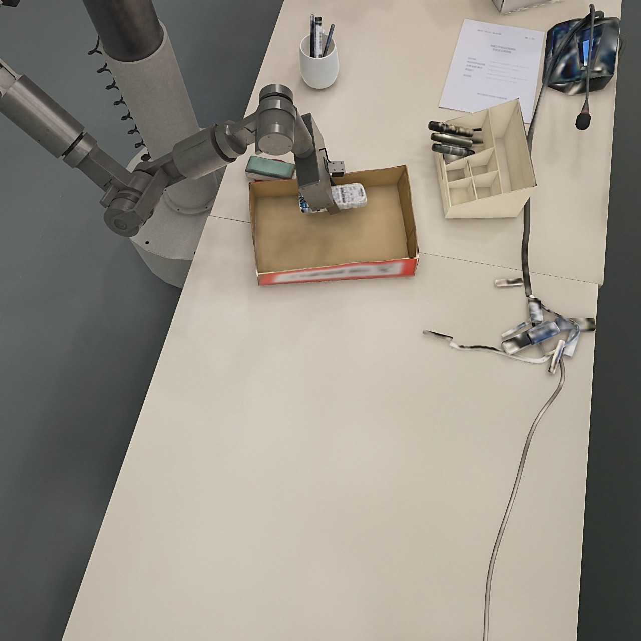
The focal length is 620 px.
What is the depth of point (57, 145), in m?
1.037
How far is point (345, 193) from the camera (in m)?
1.304
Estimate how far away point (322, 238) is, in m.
1.334
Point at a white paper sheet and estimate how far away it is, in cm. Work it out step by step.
Pixel: (493, 54)
Edges: (451, 62), (537, 77)
Span in the image = sqrt((537 - 451)**2 + (77 - 62)**2) = 87 px
Physical span ~ 20.9 cm
Distance = focal length * physical span / span in the image = 620 * 20.9 / 87 = 148.9 cm
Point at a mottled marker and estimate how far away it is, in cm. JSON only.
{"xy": [442, 126], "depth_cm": 134.2}
